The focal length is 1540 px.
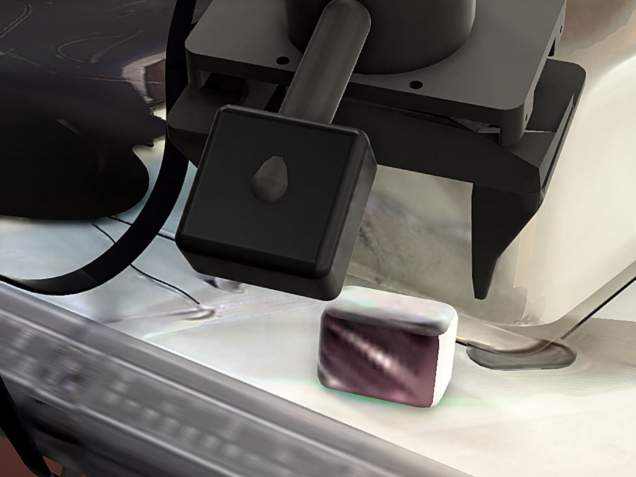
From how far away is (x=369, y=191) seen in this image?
1.325 ft

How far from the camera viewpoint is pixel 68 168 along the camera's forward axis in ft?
2.439

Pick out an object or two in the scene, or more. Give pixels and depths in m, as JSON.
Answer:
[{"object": "small rounded block", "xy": [401, 327], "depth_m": 0.552}, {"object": "black cord", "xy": [174, 184], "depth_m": 0.627}]

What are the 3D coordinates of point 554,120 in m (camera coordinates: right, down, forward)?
(0.070, -0.035, 0.457)

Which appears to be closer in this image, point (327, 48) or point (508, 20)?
point (327, 48)

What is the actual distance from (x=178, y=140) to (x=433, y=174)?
0.081 m

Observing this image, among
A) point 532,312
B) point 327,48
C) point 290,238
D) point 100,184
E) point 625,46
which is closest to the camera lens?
point 290,238

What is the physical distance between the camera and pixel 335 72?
0.410 m

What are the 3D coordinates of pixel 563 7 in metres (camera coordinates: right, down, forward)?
(0.074, -0.069, 0.463)

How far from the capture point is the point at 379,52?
0.434 m

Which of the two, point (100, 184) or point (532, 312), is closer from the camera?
point (532, 312)

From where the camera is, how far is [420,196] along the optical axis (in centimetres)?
63.3

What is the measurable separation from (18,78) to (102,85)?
0.047 meters

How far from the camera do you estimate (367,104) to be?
439 mm

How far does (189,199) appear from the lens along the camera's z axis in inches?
15.48

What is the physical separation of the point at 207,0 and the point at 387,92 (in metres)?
0.604

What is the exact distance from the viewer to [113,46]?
3.012 feet

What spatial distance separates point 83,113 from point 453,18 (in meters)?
0.410
